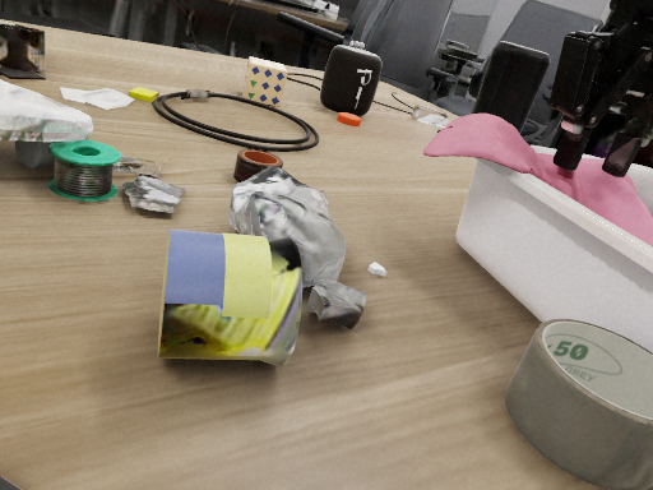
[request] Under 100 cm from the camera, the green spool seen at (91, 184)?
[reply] Yes
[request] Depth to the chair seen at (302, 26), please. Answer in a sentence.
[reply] From the lens, the chair seen at (302, 26) is about 163.5 cm away.
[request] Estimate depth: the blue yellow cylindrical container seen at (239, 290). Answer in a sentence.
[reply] From the lens, the blue yellow cylindrical container seen at (239, 290) is about 24.6 cm away.
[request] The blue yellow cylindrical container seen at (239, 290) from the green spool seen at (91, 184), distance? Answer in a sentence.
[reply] Going straight from the blue yellow cylindrical container seen at (239, 290) to the green spool seen at (91, 184) covers 21.2 cm.
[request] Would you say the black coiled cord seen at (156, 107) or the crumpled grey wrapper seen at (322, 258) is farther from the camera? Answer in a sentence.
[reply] For the black coiled cord seen at (156, 107) versus the crumpled grey wrapper seen at (322, 258), the deeper object is the black coiled cord.
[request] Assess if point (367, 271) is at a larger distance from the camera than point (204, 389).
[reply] Yes
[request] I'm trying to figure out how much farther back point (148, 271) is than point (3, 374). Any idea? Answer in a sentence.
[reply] In this image, point (148, 271) is behind point (3, 374) by roughly 10.1 cm.
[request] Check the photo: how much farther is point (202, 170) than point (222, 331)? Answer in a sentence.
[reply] The front-to-back separation from point (222, 331) back to point (202, 170) is 26.6 cm.
